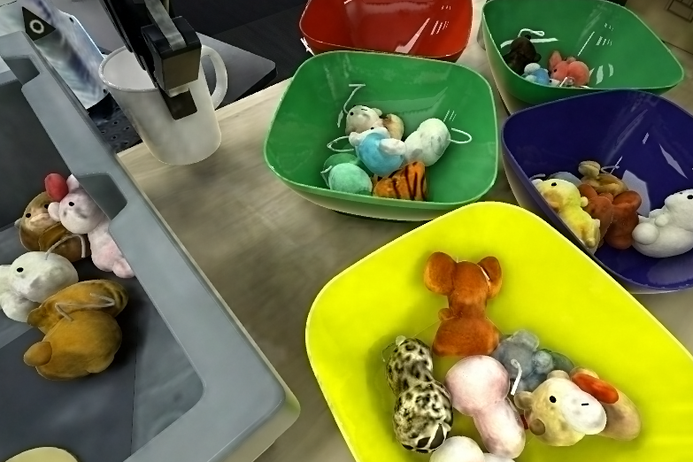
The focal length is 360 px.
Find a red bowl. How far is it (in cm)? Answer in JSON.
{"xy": [381, 20], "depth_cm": 51.3}
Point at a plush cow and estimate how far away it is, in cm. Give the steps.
Location: (561, 419)
Edges: (574, 367), (580, 438)
Size in pixels = sqrt((580 - 574)^2 + (438 - 367)^2) = 71 px
Actual size: about 4.5 cm
Distance = focal length * actual size / size in pixels = 360 * 4.5 / 71 = 22.8 cm
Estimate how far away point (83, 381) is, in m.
0.257
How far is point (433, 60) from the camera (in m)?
0.370
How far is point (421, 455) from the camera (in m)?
0.239
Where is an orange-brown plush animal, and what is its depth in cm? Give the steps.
Location: (466, 311)
Edges: (458, 356), (463, 261)
Size in pixels = sqrt((463 - 458)^2 + (356 - 261)^2) = 95 px
Actual size: about 6.8 cm
Distance = focal length * actual size / size in pixels = 360 * 6.8 / 95 = 25.8 cm
